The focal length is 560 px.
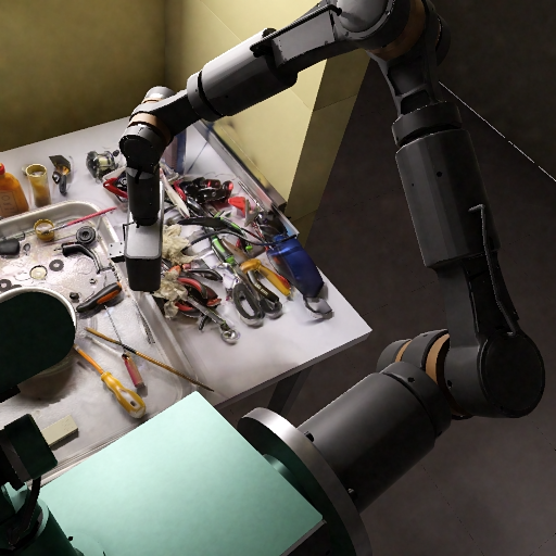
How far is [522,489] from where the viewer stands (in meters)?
1.689

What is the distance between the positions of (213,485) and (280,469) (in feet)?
0.262

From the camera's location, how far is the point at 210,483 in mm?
406

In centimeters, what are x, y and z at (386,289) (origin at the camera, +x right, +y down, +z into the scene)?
(39.2, 4.1, 201.6)

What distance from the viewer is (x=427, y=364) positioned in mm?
556

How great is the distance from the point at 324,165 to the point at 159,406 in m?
0.533

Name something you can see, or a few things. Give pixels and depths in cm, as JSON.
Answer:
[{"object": "orange black screwdriver", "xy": [106, 290], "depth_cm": 91.2}, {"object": "cream rag", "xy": [172, 291], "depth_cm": 91.1}, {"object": "yellow screwdriver", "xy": [123, 394], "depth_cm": 81.2}]

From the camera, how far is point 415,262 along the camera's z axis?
6.923ft

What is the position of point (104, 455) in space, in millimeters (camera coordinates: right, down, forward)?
(-138, 141, 443)

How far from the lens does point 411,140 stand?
54.0 centimetres

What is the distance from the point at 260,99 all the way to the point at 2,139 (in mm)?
788

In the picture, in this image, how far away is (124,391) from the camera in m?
0.816

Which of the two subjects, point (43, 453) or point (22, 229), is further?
point (22, 229)

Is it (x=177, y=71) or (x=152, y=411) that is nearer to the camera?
(x=152, y=411)

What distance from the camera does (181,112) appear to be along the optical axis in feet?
2.127

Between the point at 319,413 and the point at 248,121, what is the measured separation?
0.690 m

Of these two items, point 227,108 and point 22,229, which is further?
point 22,229

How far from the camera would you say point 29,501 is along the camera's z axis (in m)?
0.303
